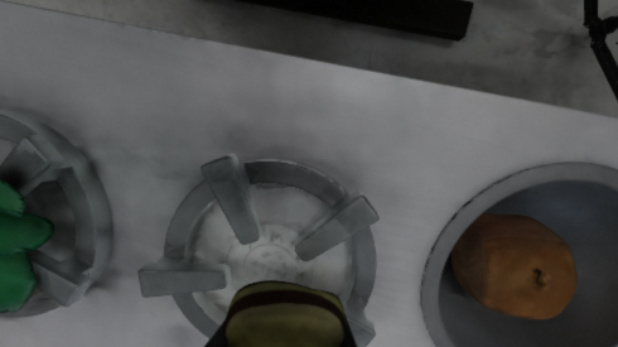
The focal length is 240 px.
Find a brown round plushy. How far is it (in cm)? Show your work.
Position in the image: (506, 250)
Edges: (486, 308), (545, 226)
Span in the image = √((545 − 486)² + (308 − 226)²) = 101 px
Physical span ≈ 7.2 cm
Depth = focal length × physical span ÷ span in the image = 240 × 7.2 ÷ 101 = 17.1 cm
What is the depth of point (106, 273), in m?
0.16
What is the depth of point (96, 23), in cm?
13.2
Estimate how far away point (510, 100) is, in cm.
13.8
